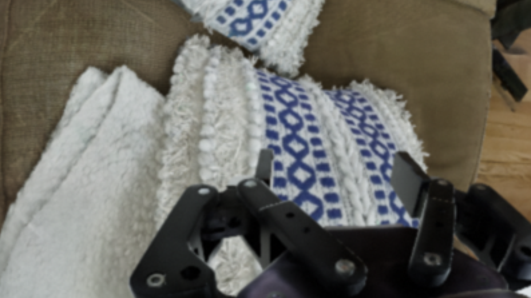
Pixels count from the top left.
1. Is the fingertip distance to point (x=234, y=54) shorter than 10 centimetres? True or false?
False
